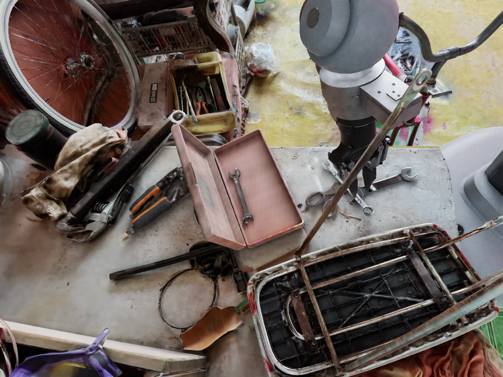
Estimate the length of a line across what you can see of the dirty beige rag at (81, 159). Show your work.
Physical size ≈ 24.0 cm
Opposite edges: (34, 214), (109, 128)
Size in the image = √((109 - 34)² + (214 - 128)²) = 114 px
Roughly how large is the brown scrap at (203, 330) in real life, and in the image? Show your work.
Physical size ≈ 10.8 cm
Opposite edges: (181, 343), (236, 311)
Size in the image = √((236 - 181)² + (343 - 311)²) = 64 px
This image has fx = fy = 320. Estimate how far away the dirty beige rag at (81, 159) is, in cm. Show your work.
Distance from the camera = focal length × physical size / size in the image = 320 × 24.0 / 114 = 67.4 cm
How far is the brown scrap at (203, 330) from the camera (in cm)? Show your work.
Distance from the camera = focal length × physical size / size in the image = 320 × 10.8 / 64 = 54.0 cm
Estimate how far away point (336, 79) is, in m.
0.376
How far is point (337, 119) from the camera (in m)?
0.414
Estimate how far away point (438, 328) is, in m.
0.261
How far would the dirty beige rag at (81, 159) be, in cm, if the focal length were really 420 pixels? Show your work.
Distance from the camera = focal length × physical size / size in the image = 420 × 24.0 / 114 = 88.4 cm
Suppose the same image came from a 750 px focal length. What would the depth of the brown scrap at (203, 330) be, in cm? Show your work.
Distance from the camera = focal length × physical size / size in the image = 750 × 10.8 / 64 = 126.6 cm
